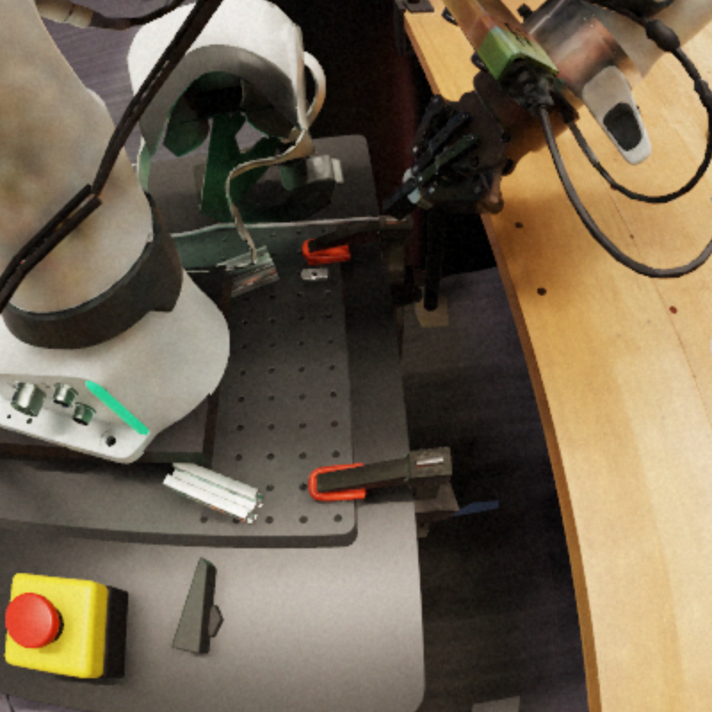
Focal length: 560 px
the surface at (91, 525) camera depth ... 15.9 inches
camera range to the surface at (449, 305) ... 59.7 inches
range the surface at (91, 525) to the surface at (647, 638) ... 17.0 inches
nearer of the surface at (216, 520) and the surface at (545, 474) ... the surface at (216, 520)
